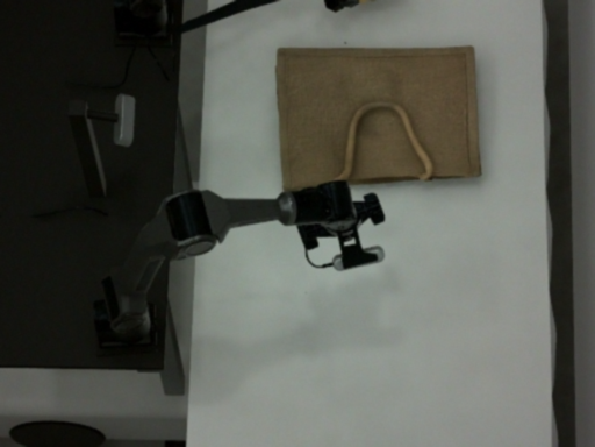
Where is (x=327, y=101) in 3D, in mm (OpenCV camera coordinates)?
(55, -225, 4497)

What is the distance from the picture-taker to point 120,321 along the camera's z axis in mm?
4096

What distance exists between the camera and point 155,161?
4400 mm

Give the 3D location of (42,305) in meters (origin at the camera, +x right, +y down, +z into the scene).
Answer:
(-0.452, 0.145, 4.295)

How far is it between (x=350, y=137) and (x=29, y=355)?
0.718 metres

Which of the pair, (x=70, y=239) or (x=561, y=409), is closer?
(x=70, y=239)

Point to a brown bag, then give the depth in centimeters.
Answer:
[396,98], 449.3 centimeters

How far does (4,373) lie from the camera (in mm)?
4874

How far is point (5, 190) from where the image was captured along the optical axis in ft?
14.386

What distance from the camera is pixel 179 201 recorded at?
12.811ft

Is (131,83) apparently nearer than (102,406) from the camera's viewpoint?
Yes

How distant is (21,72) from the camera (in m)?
4.477

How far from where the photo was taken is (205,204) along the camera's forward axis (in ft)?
12.812

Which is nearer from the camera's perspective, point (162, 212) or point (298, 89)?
point (162, 212)

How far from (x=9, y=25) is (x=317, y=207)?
2.842 ft

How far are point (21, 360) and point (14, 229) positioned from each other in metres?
0.250

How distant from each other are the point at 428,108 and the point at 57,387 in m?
0.978

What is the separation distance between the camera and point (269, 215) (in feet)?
12.920
